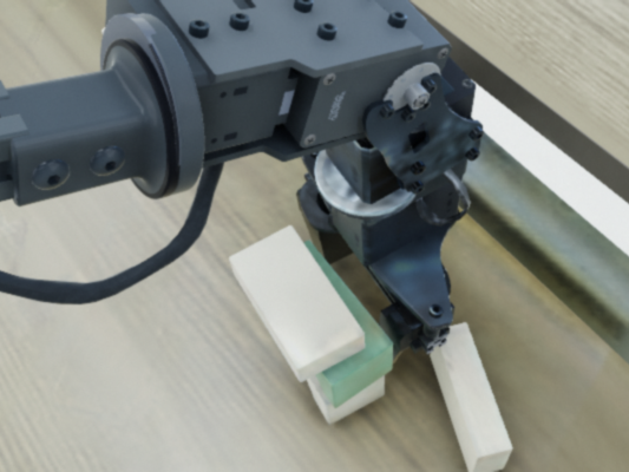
Pixel (544, 15) — depth?
(A) 30.2 cm
(B) 17.0 cm
(A)
In terms of distance from the camera, does the white rectangular block at pixel (462, 397) exceed pixel (82, 141)?
(A) No
(B) Yes
(B)
Judging from the image, how far is pixel (82, 141) from the white rectangular block at pixel (462, 397)?
(A) 33.8 cm
(B) 13.4 cm
(C) 8.4 cm
(D) 21.3 cm
(D)
Compare the depth of pixel (14, 189) and pixel (124, 368). Which is farther?
(A) pixel (14, 189)
(B) pixel (124, 368)
(B)
From the camera's point of view, is pixel (116, 361) more than 25 cm away?
(A) No
(B) Yes
(B)
What's the z-distance of pixel (261, 223) from the camera?
(A) 42.4 cm
(B) 82.9 cm
(A)
